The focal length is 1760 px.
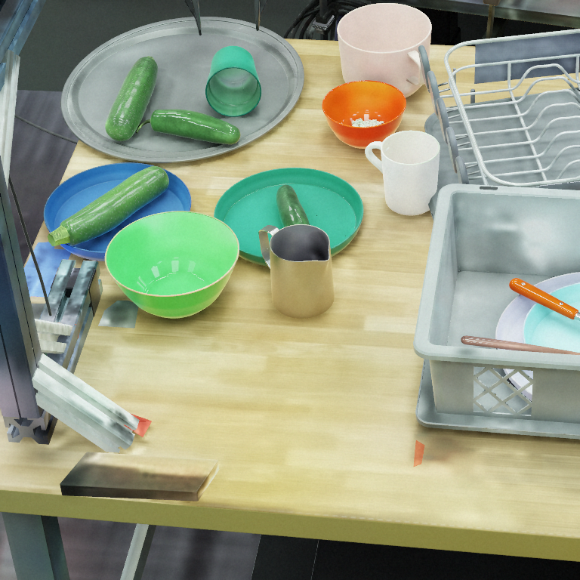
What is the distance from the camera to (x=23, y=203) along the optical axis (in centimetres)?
345.7

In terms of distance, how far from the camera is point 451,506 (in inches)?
71.26

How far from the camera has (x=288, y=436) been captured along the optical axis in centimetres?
190.1

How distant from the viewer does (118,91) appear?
95.76 inches

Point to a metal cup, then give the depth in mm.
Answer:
[298,260], 2081 mm

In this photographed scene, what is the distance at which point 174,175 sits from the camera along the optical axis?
7.345ft

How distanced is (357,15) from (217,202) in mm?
365

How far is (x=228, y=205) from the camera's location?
2212 millimetres

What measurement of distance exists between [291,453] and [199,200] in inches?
18.55

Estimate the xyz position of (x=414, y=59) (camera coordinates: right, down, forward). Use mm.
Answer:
(164, -303, 2307)

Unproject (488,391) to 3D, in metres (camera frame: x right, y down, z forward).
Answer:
(0.209, 0.107, 1.856)

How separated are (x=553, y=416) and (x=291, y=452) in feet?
0.921

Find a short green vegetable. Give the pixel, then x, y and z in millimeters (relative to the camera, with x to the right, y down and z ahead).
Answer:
[166,124], at (-163, -218, 2324)

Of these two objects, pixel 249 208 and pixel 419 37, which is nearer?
pixel 249 208

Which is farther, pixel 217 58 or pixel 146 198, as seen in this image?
pixel 217 58

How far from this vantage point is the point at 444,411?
1890 mm

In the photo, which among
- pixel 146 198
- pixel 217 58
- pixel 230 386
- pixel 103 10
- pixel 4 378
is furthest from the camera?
pixel 103 10

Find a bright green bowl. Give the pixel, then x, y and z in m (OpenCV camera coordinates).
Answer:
[173,283], at (-0.140, -0.008, 2.106)

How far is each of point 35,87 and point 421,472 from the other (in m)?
2.136

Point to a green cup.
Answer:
(236, 91)

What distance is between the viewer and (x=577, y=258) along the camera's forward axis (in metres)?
2.048
